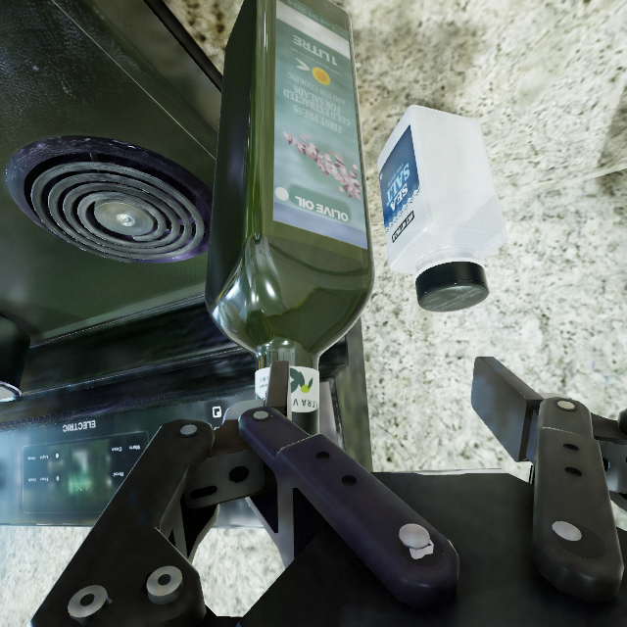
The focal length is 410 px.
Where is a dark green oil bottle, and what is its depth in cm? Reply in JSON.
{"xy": [292, 235], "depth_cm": 18.7}
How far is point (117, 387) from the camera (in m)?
0.603
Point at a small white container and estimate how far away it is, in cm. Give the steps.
Pixel: (421, 220)
Edge pixels: (381, 201), (493, 177)
Apparent size = √((493 - 381)² + (201 - 177)²) = 115 px
Physical size ≈ 9.6 cm
Depth = focal length · physical size / apparent size = 410 · 9.6 / 115 = 34.2 cm
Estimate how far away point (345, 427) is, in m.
0.402
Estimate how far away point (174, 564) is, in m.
0.068
